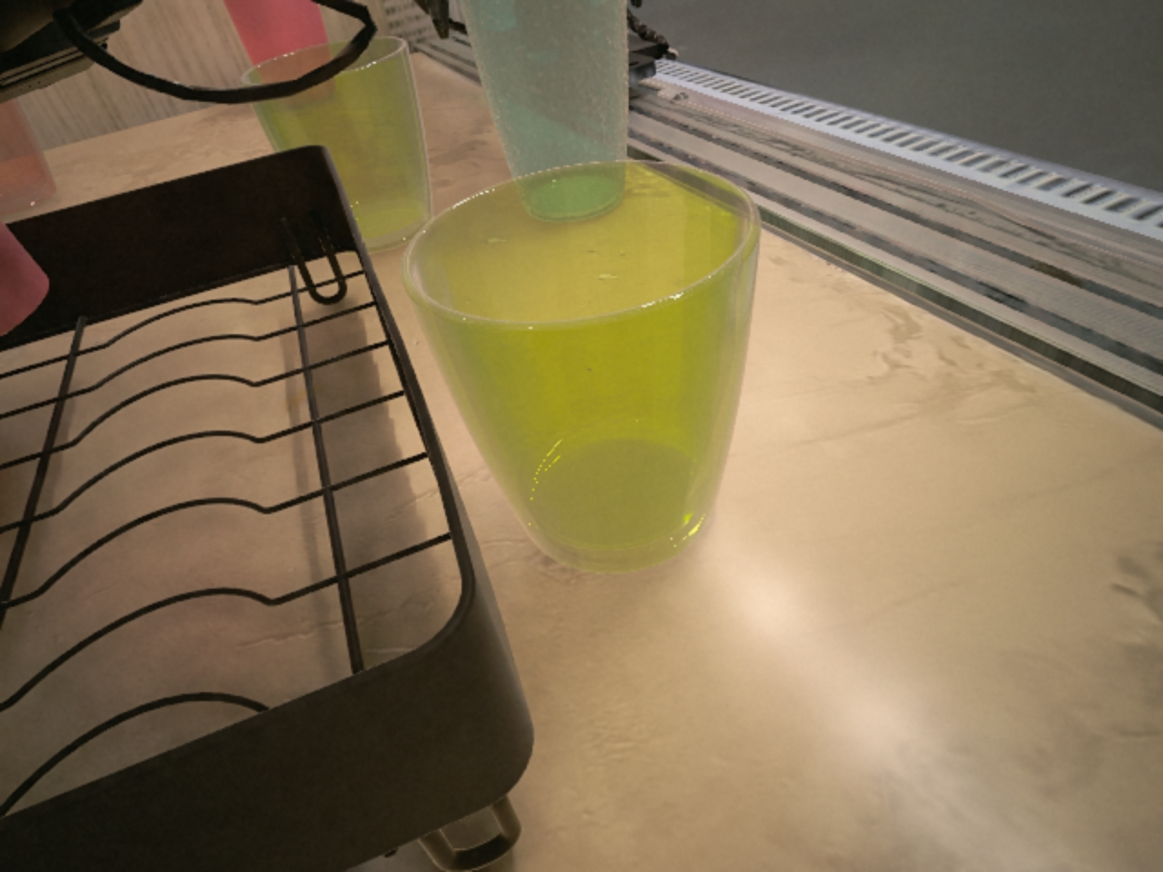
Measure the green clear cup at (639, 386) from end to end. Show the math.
Physical size ≈ 10.8 cm
Edges: (547, 170), (701, 531)
Apparent size = sqrt((701 - 547)^2 + (531 - 170)^2) = 392 px
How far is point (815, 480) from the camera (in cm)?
22.0
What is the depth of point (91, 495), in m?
0.27
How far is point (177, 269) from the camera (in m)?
0.32
